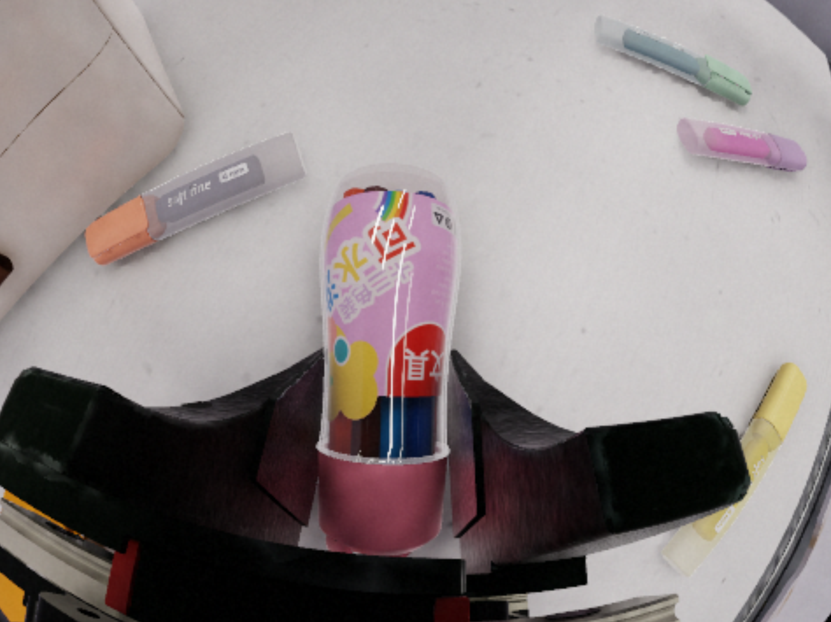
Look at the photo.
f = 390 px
Across, is the pink cylindrical pencil case at 367,235 bigger than 2 cm? True or false?

true

What depth does the camera see the orange capped marker at 260,158 at (centimeters)? Just the number.

16.2

